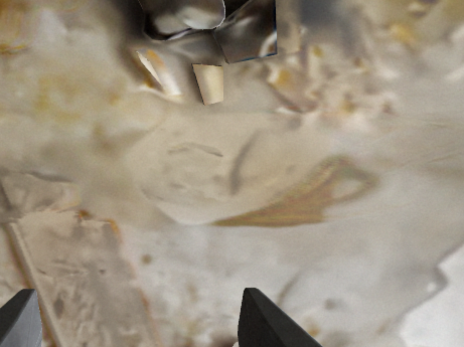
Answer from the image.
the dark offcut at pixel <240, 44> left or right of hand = right
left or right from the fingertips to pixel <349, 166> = right
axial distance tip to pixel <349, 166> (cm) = 10.2
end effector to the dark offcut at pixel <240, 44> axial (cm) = 10.3
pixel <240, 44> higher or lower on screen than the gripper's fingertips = higher
